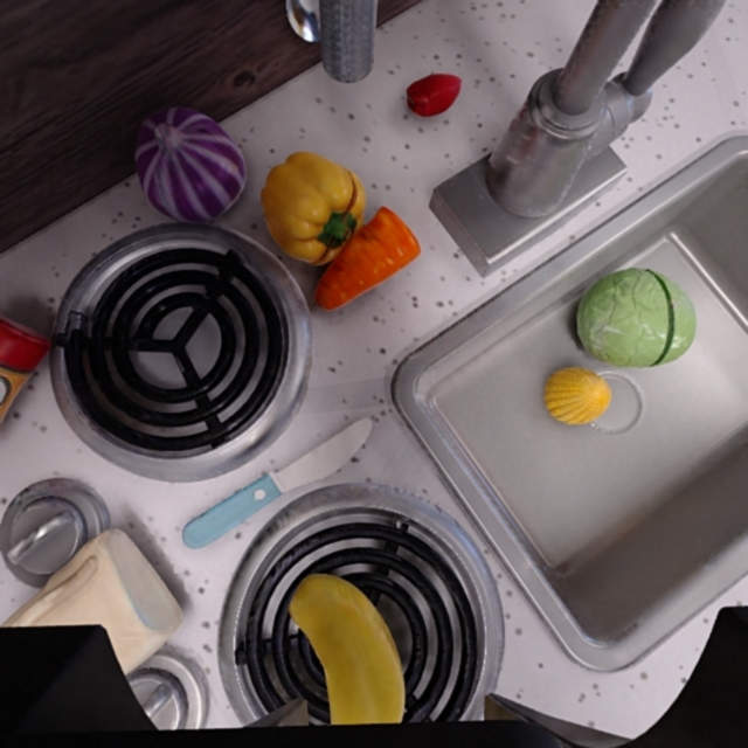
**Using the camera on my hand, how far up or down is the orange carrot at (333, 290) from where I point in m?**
0.107m up

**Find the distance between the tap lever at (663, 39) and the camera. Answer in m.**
about 0.188m

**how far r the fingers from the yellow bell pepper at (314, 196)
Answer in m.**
about 0.194m

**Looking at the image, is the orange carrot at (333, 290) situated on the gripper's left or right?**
left

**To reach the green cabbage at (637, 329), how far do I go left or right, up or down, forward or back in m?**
0.142m right; 0.083m up; 0.156m forward

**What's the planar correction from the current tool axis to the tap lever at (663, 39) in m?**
0.109m right; 0.207m up

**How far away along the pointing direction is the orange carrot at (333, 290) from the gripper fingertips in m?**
about 0.132m

